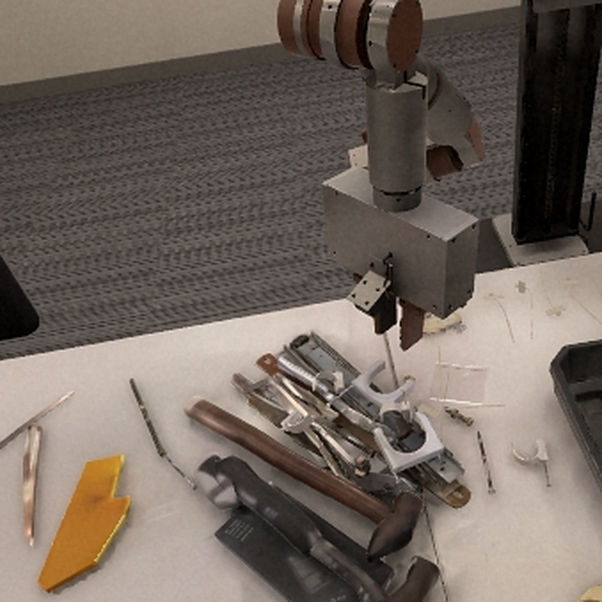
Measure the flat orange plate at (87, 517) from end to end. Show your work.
Physical size ≈ 13.7 cm
Edges: (67, 582), (122, 454)
Size in the image = √((122 − 67)² + (582 − 454)²) = 139 px
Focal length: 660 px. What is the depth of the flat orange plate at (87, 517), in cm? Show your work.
Depth = focal length × physical size / size in the image = 660 × 13.7 / 139 = 65.1 cm
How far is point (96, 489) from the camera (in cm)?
69.5
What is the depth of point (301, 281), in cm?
209.7
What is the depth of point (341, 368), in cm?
77.7
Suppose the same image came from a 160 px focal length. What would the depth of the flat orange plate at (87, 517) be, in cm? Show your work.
Depth = focal length × physical size / size in the image = 160 × 13.7 / 139 = 15.8 cm
